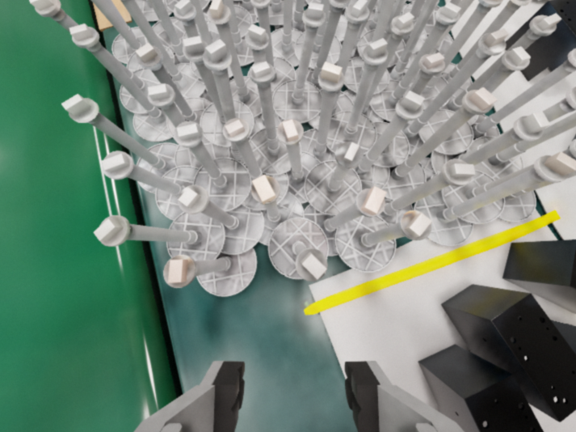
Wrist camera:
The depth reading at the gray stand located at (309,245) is 31.2 centimetres.
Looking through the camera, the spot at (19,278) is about 28.0 centimetres away.
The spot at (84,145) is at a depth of 32.2 centimetres.
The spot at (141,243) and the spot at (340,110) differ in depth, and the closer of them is the spot at (141,243).
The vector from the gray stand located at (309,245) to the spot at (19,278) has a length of 42.1 centimetres.
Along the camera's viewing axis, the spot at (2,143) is 31.8 centimetres out.
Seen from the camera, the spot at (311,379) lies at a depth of 28.5 centimetres.
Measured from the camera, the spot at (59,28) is 36.8 centimetres away.
